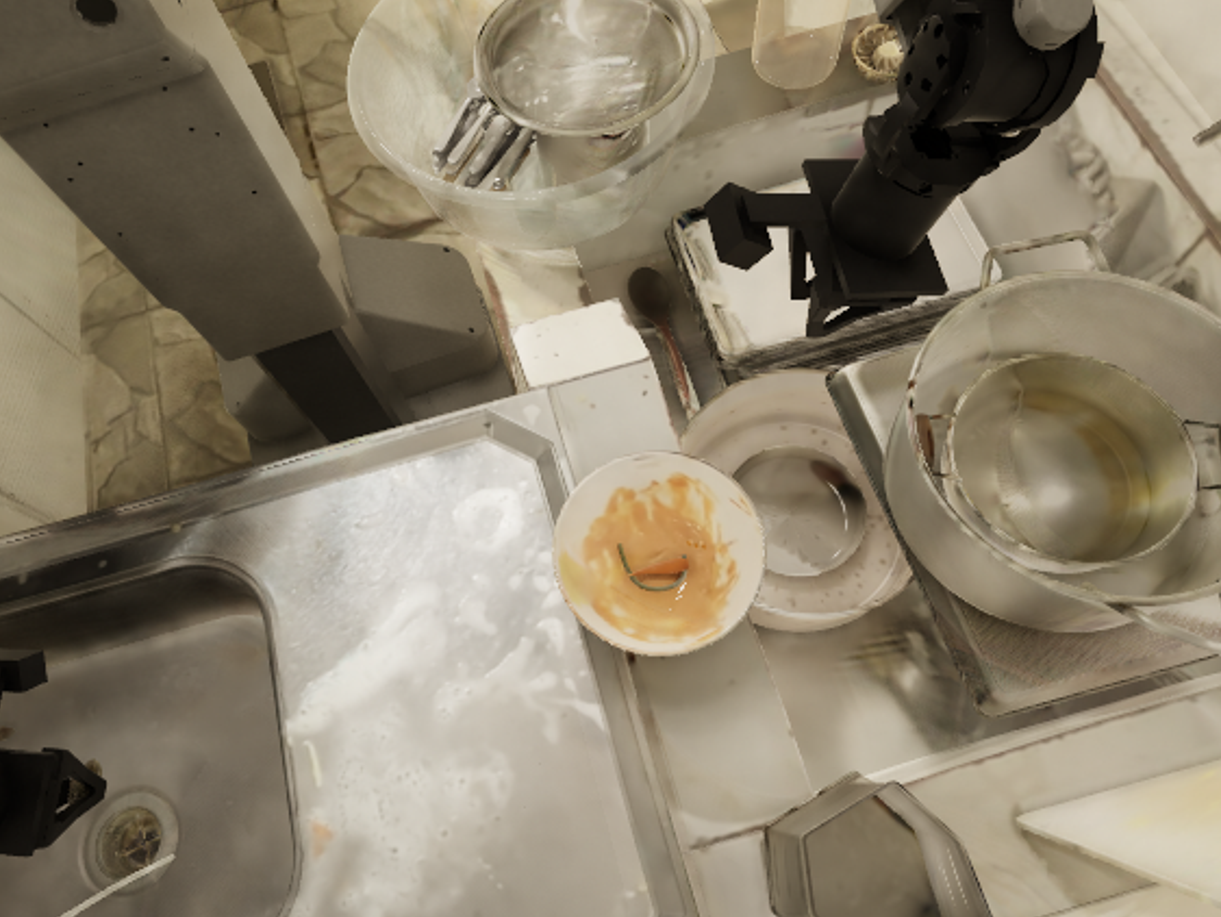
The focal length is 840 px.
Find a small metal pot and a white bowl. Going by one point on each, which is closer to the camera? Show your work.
Small metal pot: pixel (1104, 487), depth ≈ 90.1 cm
White bowl: pixel (672, 524), depth ≈ 74.6 cm
Depths: 74.6 < 90.1
Answer: white bowl
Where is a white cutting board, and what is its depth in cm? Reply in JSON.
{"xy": [1213, 820], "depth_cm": 53.2}
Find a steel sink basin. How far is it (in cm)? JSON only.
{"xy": [90, 616], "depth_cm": 83.6}
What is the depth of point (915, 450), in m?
0.794
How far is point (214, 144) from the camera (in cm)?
76.4
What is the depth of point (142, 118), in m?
0.720
